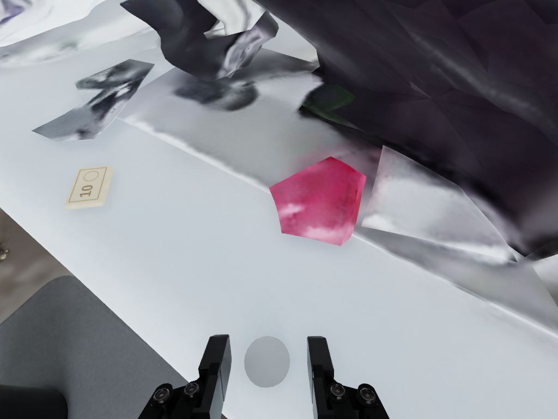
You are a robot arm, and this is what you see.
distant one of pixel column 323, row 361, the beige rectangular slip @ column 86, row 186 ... The beige rectangular slip @ column 86, row 186
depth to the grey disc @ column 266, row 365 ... 136mm
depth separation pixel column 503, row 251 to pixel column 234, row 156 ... 65mm
